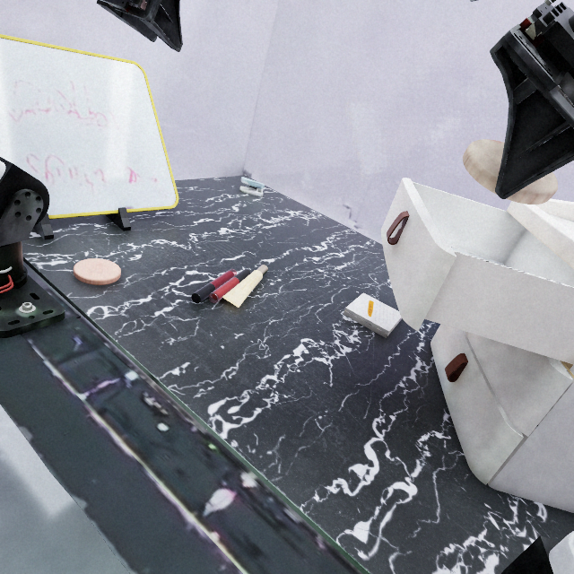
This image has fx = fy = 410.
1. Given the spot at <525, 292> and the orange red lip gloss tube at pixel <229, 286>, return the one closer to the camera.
The spot at <525, 292>.
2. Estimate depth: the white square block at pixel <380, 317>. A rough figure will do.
About 0.66m.
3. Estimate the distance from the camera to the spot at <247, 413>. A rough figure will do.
About 0.43m.
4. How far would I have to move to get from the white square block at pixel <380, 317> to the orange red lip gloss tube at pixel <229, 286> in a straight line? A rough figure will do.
About 0.25m.
